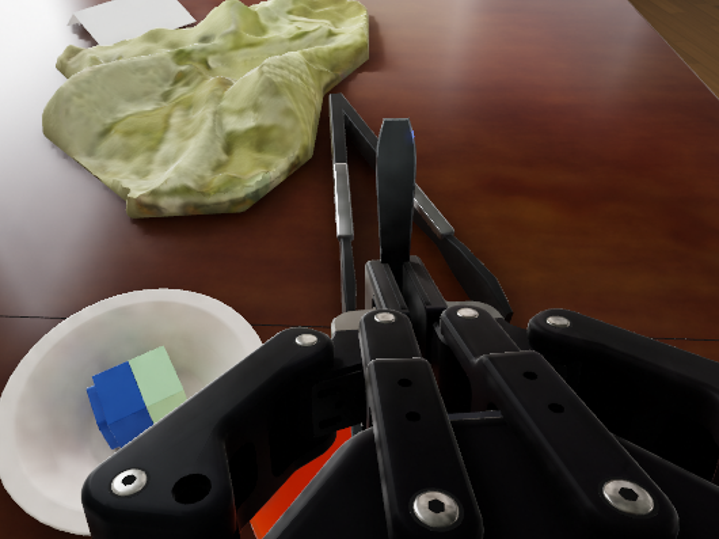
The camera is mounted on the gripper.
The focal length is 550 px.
**Along the viewing direction, how far away is the yellow-green cloth at (129, 121) (cm)? Reply in plain English.**
Somewhere near 46.5 centimeters.

**Tell me: the dark spoon at (394, 231) or the spot at pixel (609, 414), which is nearer the camera? Reply in plain English.**
The spot at pixel (609, 414), by the look of it.

**Who's farther from the camera here, the spot at pixel (535, 405) or the spot at pixel (636, 413)? Reply in plain English.**
Looks like the spot at pixel (636, 413).

**What's the camera's distance to the spot at pixel (531, 182) (cm)? Reply in plain English.**
The camera is 45.6 centimeters from the spot at pixel (531, 182).

**Report the depth value at the spot at pixel (546, 383). Answer in cm. Reply in plain English.**
9.8 centimeters, roughly.

**Is the distance from the camera to the spot at pixel (467, 6) smaller than the distance from the camera to the spot at pixel (381, 211)?**
no

**How far from the spot at pixel (535, 405) is the spot at pixel (546, 383) (cm)? Reply in plain English.**
roughly 0.7 centimeters

